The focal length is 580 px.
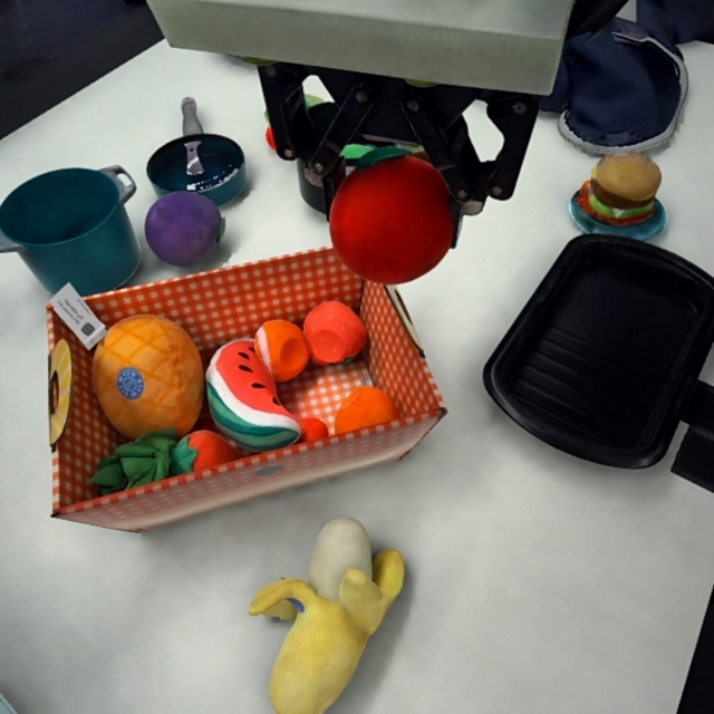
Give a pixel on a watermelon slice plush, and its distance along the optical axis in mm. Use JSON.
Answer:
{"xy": [239, 377], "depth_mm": 454}

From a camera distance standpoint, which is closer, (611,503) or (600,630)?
(600,630)

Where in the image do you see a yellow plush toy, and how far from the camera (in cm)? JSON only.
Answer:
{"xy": [337, 596], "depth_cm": 36.9}

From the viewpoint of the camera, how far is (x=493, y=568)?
0.427 metres

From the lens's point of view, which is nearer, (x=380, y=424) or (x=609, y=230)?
(x=380, y=424)

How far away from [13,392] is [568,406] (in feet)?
1.632

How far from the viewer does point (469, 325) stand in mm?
560

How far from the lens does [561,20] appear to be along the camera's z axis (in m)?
0.157

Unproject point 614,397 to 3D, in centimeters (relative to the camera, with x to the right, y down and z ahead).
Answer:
(22.5, 3.6, 50.7)

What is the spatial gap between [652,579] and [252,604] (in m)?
0.284

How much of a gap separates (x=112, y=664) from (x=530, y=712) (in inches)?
11.08

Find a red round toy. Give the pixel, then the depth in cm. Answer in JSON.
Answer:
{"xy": [380, 205], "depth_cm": 31.7}

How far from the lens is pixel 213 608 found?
417 mm

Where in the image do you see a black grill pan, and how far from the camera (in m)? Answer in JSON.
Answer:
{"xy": [582, 380], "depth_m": 0.518}

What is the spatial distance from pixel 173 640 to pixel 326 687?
12.4 centimetres

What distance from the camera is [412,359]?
432 mm

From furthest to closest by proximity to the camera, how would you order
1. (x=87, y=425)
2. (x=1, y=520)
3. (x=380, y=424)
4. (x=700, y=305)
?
(x=700, y=305) → (x=1, y=520) → (x=87, y=425) → (x=380, y=424)

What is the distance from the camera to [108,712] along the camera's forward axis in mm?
381

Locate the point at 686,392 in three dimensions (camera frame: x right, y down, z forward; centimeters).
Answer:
(27.0, 2.9, 47.6)

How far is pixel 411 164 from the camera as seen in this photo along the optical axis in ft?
1.078

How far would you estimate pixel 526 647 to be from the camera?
0.396 m
